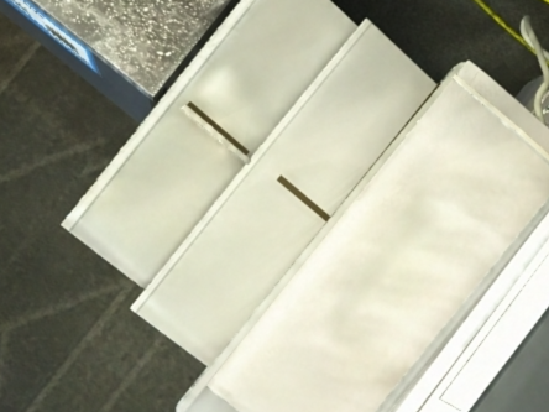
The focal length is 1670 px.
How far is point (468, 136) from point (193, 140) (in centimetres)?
25.0

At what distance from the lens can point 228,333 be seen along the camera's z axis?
147.2cm

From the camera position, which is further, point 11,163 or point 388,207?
point 11,163

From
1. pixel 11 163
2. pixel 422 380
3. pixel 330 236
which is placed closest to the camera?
pixel 422 380

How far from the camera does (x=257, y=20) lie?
1.416m

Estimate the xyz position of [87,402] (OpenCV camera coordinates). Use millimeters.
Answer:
(-259, 271, 2307)

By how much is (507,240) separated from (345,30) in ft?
0.798

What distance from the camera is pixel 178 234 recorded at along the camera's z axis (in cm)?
143.5

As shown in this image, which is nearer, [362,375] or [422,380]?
[422,380]

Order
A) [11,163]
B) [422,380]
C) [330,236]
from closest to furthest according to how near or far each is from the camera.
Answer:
[422,380] < [330,236] < [11,163]

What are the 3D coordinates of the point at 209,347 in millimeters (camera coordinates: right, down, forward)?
(-57, 124, 1468)

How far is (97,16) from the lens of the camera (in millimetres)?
1469

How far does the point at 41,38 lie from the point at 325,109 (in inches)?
29.70

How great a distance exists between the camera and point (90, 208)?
1399 mm

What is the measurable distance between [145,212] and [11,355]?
941 millimetres

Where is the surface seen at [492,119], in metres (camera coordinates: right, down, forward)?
(0.194, -0.077, 1.491)

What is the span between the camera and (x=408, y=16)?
7.751 ft

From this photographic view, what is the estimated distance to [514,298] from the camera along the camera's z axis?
4.173 feet

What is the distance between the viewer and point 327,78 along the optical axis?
144.9cm

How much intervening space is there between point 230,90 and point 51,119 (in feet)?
3.085

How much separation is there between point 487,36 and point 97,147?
0.571 meters

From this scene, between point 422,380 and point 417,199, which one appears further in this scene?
point 417,199

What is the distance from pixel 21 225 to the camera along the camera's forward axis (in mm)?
2312
